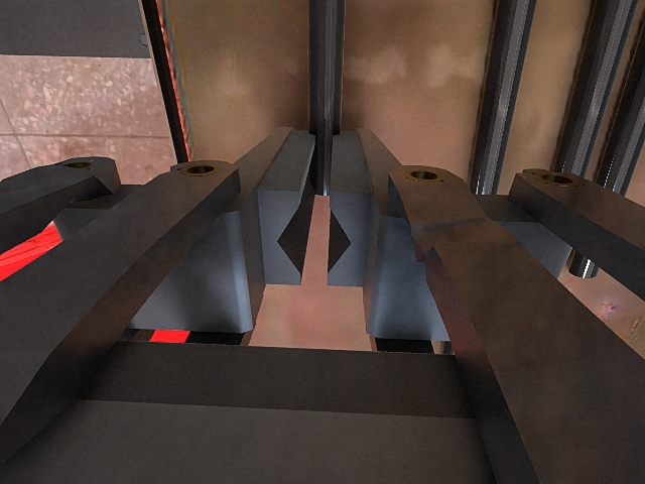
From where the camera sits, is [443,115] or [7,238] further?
[443,115]

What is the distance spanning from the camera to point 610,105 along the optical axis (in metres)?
0.111

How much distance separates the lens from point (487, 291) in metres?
0.024

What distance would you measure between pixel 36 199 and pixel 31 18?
0.395 metres

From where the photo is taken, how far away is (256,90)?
0.371 feet

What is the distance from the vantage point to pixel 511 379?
17mm

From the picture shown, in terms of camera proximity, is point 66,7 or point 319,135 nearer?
point 319,135

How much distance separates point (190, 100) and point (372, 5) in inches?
2.69

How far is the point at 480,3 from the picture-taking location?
9.9cm

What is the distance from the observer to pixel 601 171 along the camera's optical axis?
119 mm

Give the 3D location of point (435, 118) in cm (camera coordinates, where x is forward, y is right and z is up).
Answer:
(11.5, 4.1, 4.4)

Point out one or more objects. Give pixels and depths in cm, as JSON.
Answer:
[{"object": "thin black tube", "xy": [486, 174], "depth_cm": 11.7}]

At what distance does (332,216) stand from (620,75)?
10.8 cm

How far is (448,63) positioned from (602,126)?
6.1 cm

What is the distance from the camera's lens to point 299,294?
0.518 ft

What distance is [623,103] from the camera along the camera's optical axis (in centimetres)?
10.7

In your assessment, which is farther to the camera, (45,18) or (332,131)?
(45,18)

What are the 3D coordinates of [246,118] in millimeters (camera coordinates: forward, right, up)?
(118, -28, 45)
